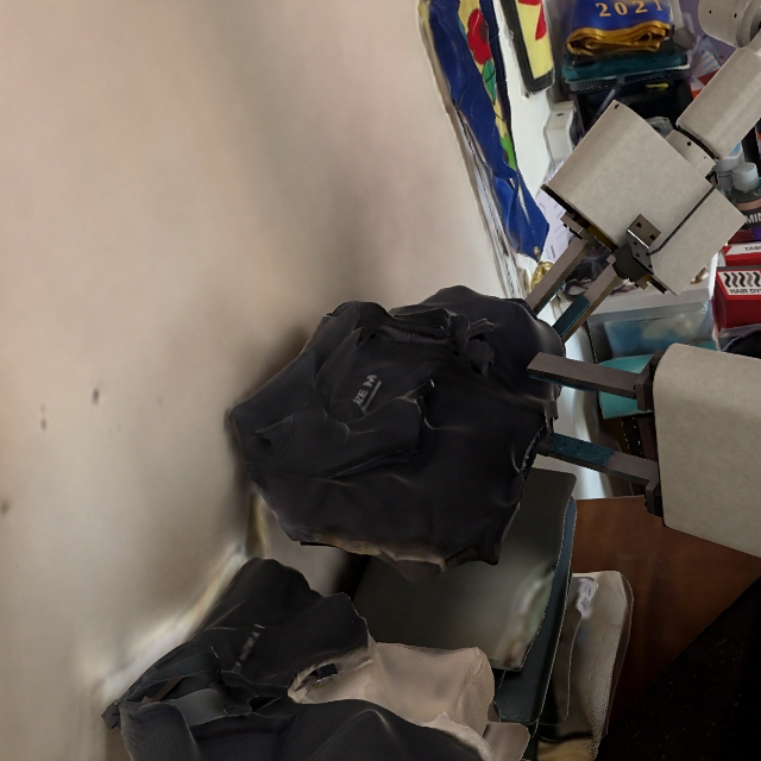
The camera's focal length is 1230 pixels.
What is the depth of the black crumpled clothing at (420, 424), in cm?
89.3
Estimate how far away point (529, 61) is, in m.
1.683
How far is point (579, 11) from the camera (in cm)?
177.2
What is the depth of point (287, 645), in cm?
78.5
